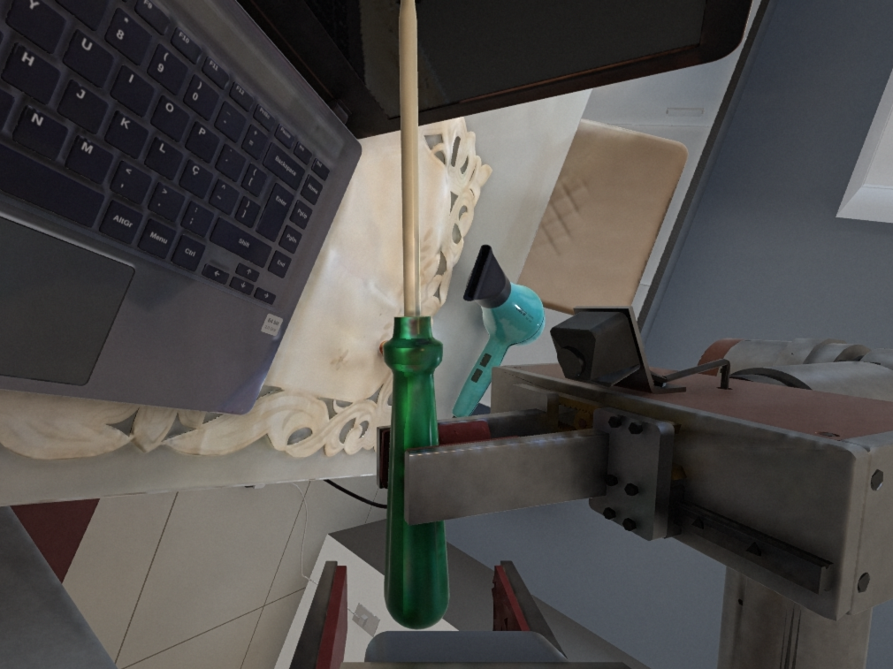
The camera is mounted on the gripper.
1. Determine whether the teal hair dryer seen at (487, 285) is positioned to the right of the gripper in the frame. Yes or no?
yes
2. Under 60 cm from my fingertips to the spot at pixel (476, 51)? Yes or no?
yes
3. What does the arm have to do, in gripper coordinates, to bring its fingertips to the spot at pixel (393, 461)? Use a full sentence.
Move 0.8 cm to the left, 3.8 cm up and 1.4 cm forward.
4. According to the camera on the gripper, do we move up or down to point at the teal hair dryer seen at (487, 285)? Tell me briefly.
Should be up.
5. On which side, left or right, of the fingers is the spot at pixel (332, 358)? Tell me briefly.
Confirmed: left.
